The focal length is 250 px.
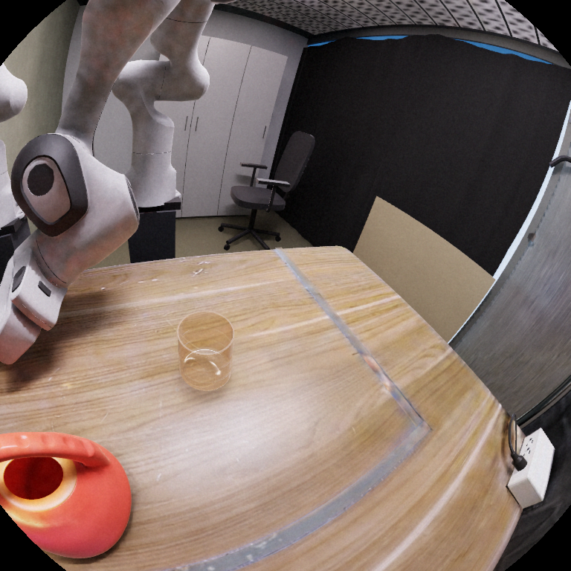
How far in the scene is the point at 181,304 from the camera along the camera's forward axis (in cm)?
35.6

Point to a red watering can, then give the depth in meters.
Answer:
[105,486], 0.109 meters

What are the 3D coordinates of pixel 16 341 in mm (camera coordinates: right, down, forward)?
(-286, 60, 146)

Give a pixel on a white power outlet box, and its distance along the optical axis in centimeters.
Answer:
(511,449), 21.2 centimeters

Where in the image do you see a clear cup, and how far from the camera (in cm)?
[217,337], 29.1 cm

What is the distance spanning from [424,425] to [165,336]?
0.385 meters

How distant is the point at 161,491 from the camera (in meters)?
0.155

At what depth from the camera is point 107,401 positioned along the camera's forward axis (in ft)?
0.675

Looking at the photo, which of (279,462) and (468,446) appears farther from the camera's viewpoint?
(468,446)

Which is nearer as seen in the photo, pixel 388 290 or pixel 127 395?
pixel 127 395

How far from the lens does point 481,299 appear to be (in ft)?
3.904

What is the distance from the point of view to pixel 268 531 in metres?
0.149

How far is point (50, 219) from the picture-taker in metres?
0.163

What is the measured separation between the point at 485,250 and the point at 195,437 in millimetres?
1649

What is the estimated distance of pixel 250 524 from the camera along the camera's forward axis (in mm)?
152

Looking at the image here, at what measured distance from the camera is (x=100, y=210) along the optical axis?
208 millimetres

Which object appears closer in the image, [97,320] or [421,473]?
[421,473]

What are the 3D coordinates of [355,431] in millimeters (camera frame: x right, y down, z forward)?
(85, 178, 258)

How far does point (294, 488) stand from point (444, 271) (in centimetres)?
161.4

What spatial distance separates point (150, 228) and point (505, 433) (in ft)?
3.093
